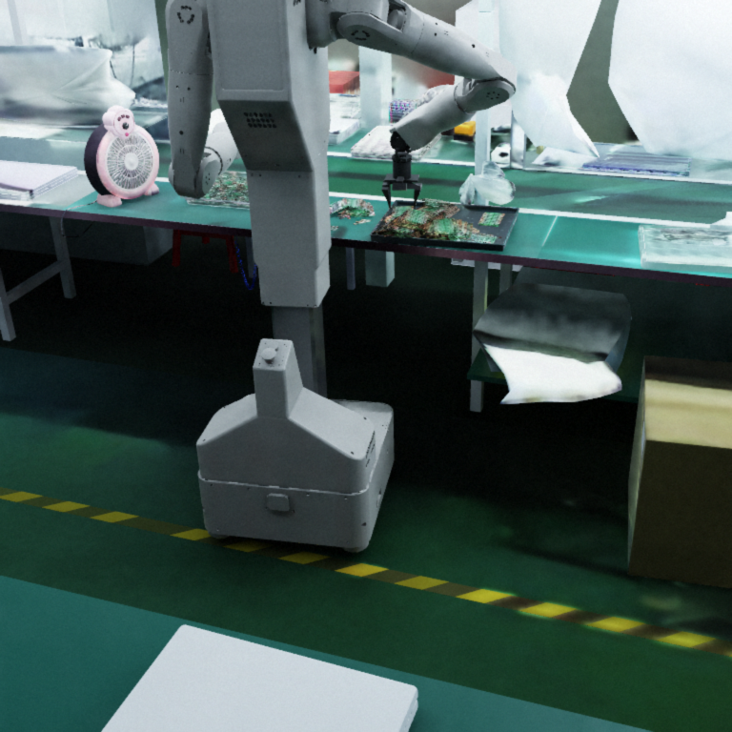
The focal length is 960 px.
The estimated depth of the black tray located at x=467, y=211 from the camera is 3.07 meters.
The estimated depth of the white sack located at x=559, y=358 from the camera is 2.77 meters.
The estimated depth of the plastic bag located at x=499, y=191 from the camera is 3.04 meters.
The estimated depth of the translucent container located at x=685, y=255 from the camera is 2.67 meters.
The estimated depth of point x=489, y=91 from the camera is 2.53 meters.
The estimated depth of the pink desk fan located at x=117, y=150 from the camera is 3.16 meters.
